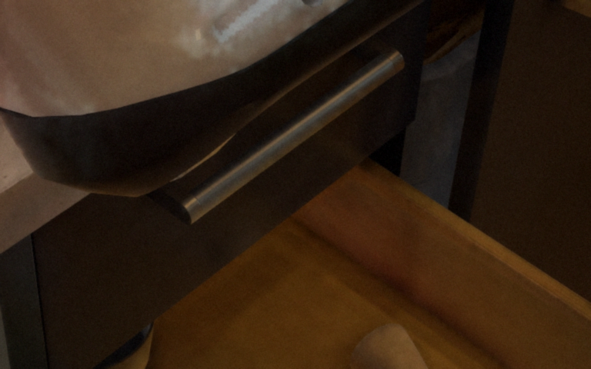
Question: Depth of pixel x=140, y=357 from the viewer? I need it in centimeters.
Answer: 90.8 centimetres

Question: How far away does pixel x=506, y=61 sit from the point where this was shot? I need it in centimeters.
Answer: 87.9 centimetres

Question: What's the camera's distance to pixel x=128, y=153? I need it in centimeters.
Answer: 47.5 centimetres

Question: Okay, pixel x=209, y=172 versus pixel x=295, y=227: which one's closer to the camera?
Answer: pixel x=209, y=172

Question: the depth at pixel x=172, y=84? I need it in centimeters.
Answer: 46.9 centimetres

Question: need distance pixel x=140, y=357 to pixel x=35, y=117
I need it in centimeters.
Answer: 44.6 centimetres

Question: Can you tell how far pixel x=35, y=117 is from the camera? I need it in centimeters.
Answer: 48.1 centimetres

